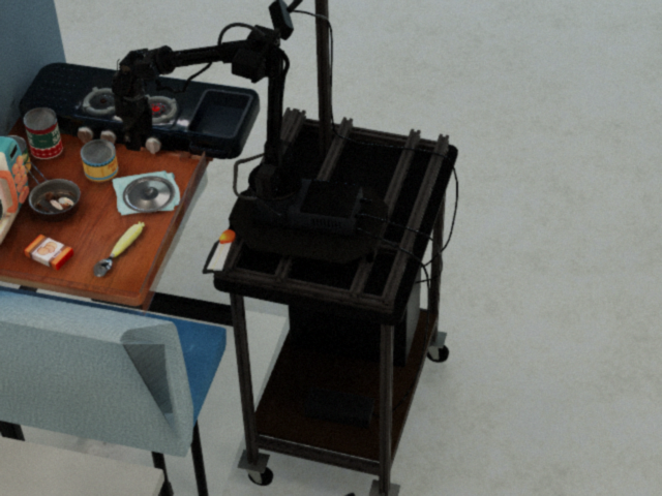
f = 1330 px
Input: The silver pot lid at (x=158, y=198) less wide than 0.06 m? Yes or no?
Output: No.
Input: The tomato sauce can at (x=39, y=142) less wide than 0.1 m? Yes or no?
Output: Yes.
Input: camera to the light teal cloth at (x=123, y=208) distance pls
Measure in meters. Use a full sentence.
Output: In camera coordinates, the light teal cloth at (x=123, y=208) has a depth of 2.52 m.
